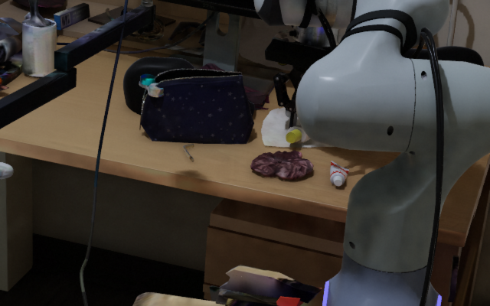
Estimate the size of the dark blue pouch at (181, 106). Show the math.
Real size ≈ 19.4 cm
Edge pixels: (141, 106), (250, 106)
Size in the image = 250 - 141 = 109 px
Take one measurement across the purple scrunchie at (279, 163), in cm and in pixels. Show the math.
Real size ≈ 11.1 cm
Edge pixels: (250, 165), (313, 165)
Size in the image = 313 - 250 = 63 px
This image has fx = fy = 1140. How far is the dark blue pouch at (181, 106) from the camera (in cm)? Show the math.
Distance from the camera = focal length * real size / size in the image = 1140 * 19.4 / 109 = 202.9 cm
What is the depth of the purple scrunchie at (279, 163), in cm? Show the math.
Distance from the camera = focal length * real size / size in the image = 1140 * 11.1 / 63 = 200.9 cm
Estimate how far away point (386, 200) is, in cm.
133.2
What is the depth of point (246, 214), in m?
2.038
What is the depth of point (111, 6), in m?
2.709
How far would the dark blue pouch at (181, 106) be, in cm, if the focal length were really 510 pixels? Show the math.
Distance from the camera = focal length * real size / size in the image = 510 * 19.4 / 109 = 90.8 cm
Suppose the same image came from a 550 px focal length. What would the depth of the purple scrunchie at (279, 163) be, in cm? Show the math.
Distance from the camera = focal length * real size / size in the image = 550 * 11.1 / 63 = 96.9 cm
